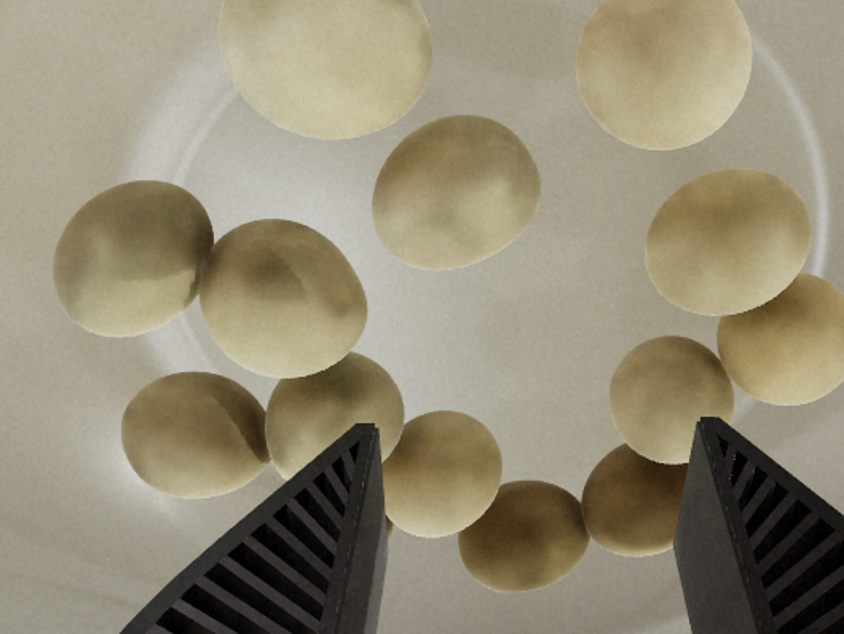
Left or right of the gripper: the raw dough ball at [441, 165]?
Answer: left
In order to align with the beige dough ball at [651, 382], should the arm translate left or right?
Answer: right
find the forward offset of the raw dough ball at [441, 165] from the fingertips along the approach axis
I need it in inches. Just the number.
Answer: 1.8
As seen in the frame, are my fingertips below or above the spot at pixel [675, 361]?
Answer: below
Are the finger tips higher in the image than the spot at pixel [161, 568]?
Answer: yes
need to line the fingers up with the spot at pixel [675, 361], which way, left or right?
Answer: right
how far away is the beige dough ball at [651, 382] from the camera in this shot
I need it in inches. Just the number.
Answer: 7.3
